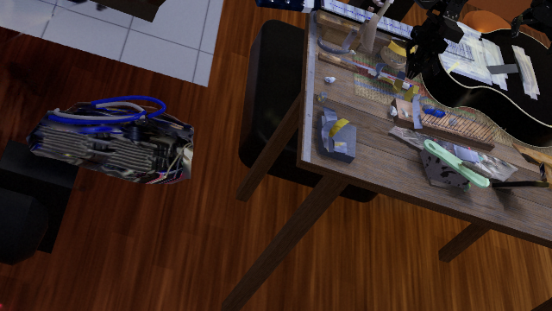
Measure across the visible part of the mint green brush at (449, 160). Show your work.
Real span ≈ 18.2 cm
Endpoints: (423, 146), (488, 182)
Span in pixels = √((488 − 423)² + (182 − 146)²) = 74 px
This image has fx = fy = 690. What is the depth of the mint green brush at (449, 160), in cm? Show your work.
Distance from the camera = focal length × real span ÷ span in pixels = 690 × 18.2 ÷ 74 = 169.7 cm
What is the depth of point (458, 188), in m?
1.719
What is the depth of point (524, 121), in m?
1.891
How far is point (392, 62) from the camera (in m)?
1.906
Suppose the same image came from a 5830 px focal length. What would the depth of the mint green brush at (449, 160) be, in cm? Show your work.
Distance from the camera = focal length × real span ÷ span in pixels = 5830 × 18.2 ÷ 74 = 1433.9 cm
